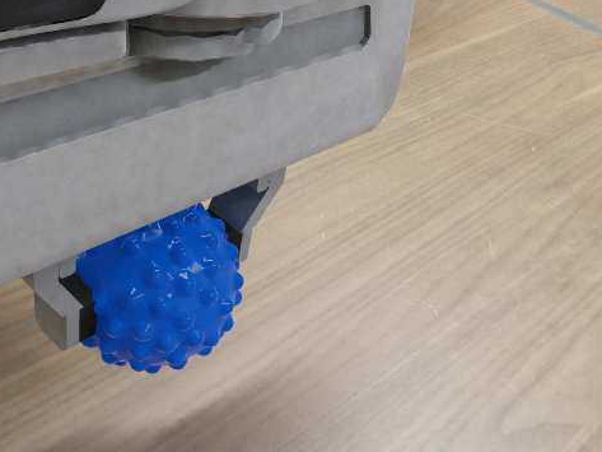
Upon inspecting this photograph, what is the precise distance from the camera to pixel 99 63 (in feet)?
0.592

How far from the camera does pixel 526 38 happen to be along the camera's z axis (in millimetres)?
718

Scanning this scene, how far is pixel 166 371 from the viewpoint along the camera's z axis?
352 millimetres

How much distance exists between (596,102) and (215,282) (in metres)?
0.466

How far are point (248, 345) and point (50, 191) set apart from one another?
185 millimetres

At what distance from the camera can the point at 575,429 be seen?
36.3 centimetres

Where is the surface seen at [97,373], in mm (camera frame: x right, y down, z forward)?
(-87, 63, 344)

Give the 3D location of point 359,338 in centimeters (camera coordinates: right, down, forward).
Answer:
(2.8, 5.4, 38.7)

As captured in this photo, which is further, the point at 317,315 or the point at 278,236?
the point at 278,236

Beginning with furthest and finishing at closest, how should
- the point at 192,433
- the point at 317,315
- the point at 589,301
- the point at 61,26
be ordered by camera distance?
the point at 589,301, the point at 317,315, the point at 192,433, the point at 61,26

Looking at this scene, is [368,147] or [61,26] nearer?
[61,26]

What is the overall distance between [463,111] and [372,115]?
0.309 metres

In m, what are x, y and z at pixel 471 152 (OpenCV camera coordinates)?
(0.114, -0.049, 0.546)

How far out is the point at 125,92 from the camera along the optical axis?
20.7 centimetres

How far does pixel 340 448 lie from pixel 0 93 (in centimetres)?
21.5

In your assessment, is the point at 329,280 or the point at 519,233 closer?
the point at 329,280

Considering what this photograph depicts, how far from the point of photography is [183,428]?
0.329 meters

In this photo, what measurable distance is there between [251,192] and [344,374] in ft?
0.379

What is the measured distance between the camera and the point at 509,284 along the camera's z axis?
43.9 cm

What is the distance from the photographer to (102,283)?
0.255 metres

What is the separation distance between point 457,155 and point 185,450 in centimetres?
29.7

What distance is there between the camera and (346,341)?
384 mm

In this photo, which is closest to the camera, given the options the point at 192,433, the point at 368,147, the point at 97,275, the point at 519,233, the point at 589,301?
the point at 97,275
